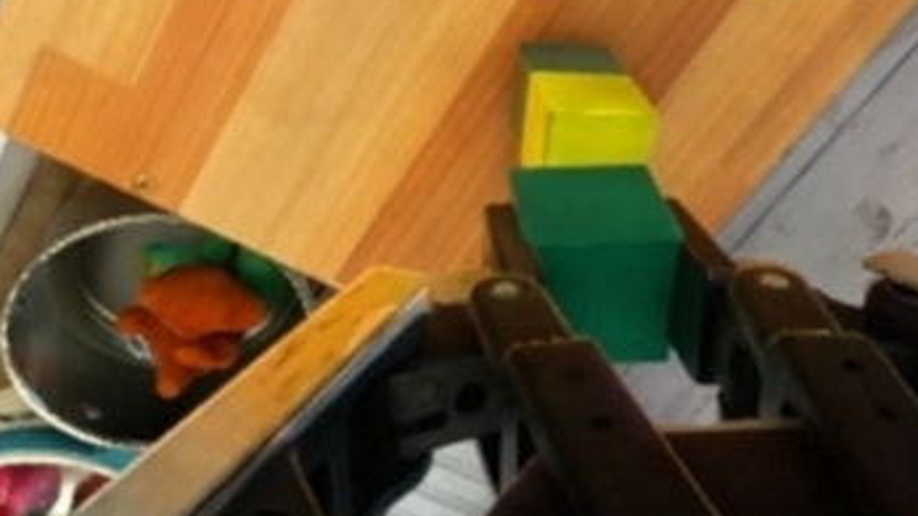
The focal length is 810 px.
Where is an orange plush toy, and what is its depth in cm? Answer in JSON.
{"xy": [186, 308], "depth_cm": 35.1}
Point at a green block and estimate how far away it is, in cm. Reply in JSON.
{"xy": [562, 54], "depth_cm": 25.0}
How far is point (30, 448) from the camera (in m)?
0.370
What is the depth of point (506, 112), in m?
0.271
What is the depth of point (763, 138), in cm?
28.0
